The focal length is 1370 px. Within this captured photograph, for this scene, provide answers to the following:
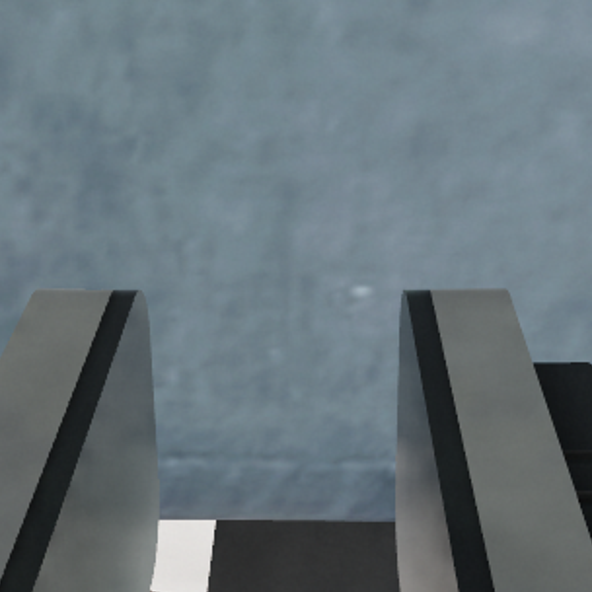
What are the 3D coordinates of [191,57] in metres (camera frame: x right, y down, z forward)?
(-0.017, -0.039, 0.225)

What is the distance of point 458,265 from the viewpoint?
241 millimetres

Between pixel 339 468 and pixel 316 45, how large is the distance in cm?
8.2

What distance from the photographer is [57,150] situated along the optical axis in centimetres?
23.3

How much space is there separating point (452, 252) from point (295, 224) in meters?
0.03

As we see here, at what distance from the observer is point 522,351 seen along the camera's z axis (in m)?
0.08

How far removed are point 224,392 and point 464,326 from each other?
17.2 cm

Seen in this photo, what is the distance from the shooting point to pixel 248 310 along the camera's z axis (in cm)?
24.6

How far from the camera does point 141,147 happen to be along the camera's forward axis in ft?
0.76

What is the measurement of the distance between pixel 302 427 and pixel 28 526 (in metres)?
0.19

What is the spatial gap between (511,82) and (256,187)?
0.05 m

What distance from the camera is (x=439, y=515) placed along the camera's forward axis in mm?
69

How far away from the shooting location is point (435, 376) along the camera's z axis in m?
0.08

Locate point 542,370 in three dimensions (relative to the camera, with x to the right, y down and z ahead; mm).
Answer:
(16, 5, 87)

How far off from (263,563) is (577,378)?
1.425ft

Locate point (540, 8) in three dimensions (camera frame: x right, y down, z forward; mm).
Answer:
(40, -47, 221)

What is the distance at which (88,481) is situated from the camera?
0.241 feet

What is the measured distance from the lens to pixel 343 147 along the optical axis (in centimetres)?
23.2
